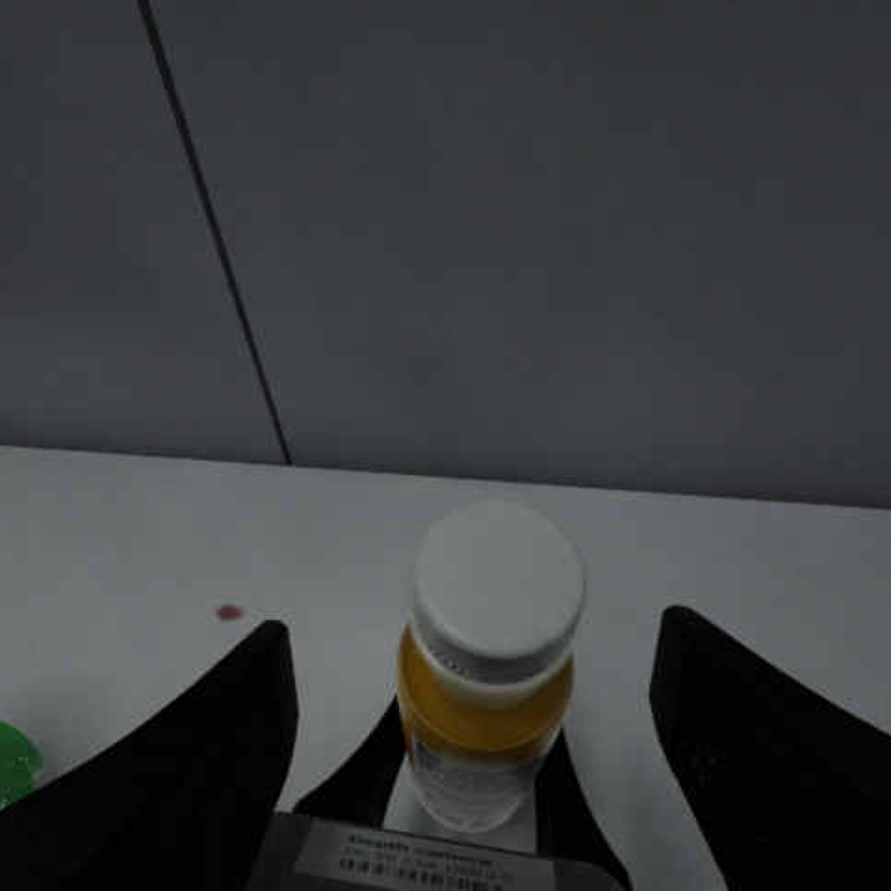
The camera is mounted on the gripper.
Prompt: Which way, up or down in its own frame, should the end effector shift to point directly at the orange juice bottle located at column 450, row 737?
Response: In gripper coordinates, the vertical direction toward the orange juice bottle located at column 450, row 737 is down.

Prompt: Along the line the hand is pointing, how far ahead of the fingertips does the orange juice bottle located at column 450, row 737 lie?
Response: Approx. 3.2 centimeters.

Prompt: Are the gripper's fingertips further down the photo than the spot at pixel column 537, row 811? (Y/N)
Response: N.

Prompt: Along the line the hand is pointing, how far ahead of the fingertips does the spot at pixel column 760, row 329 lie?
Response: Approx. 20.5 centimeters.

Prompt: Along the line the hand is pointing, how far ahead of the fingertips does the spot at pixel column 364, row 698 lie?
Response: Approx. 17.5 centimeters.

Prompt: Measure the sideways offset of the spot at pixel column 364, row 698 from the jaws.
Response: 4.8 centimeters to the left to line up with the spot at pixel column 364, row 698.

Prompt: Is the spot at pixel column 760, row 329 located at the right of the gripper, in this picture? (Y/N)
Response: Y

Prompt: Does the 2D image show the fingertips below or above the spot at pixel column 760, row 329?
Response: In the 2D image, the fingertips are below the spot at pixel column 760, row 329.

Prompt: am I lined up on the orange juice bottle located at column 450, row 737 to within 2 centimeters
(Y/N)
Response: N

